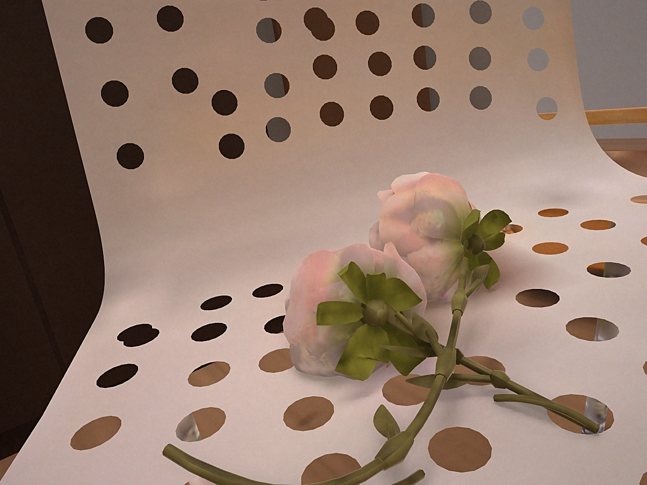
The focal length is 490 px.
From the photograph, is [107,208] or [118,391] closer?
[118,391]

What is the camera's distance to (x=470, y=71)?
42.5 cm

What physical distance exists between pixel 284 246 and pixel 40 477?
0.732 feet

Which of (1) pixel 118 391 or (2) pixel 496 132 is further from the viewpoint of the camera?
(2) pixel 496 132

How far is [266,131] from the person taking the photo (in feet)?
3.540

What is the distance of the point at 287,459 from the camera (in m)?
0.174

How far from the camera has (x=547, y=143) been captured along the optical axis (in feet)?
1.420

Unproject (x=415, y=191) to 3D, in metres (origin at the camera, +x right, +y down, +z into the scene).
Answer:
(0.047, -0.026, 0.250)

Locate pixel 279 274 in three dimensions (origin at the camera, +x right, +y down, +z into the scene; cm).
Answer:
(-3.1, 2.2, 34.4)

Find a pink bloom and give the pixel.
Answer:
(415,221)

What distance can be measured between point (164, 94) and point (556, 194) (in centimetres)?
32.6

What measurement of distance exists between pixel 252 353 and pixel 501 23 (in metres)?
0.363

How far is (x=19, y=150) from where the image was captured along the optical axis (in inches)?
31.84

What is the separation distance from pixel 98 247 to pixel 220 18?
2.086ft

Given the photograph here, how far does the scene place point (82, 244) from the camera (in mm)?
885

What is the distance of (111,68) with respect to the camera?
38.2cm

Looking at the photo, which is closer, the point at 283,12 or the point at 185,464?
the point at 185,464

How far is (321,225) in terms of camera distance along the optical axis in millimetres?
391
